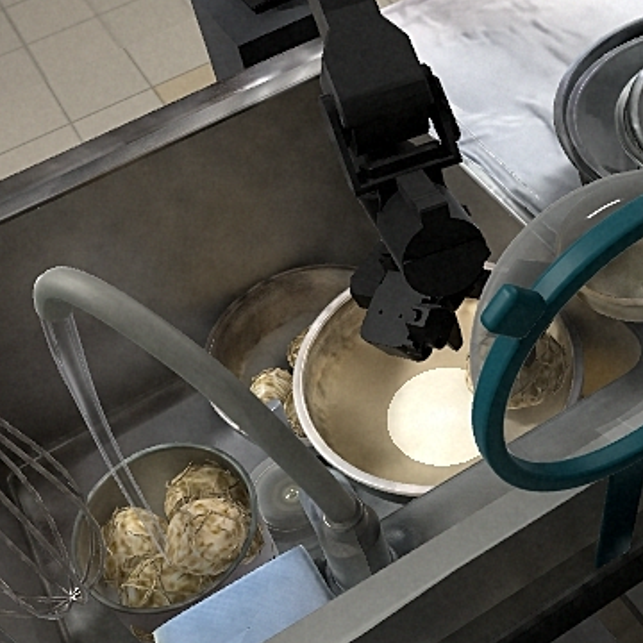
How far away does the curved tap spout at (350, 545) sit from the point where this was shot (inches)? 23.3 inches
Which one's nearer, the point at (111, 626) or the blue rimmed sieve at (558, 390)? The blue rimmed sieve at (558, 390)
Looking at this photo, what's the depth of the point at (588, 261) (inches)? 14.7 inches
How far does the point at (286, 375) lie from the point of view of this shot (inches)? 42.3 inches
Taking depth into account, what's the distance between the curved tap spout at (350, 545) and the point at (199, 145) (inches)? 20.2 inches
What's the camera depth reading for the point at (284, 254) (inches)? 44.5 inches
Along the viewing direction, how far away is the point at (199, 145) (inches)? 38.7 inches
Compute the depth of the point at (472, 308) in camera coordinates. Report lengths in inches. 35.6 inches
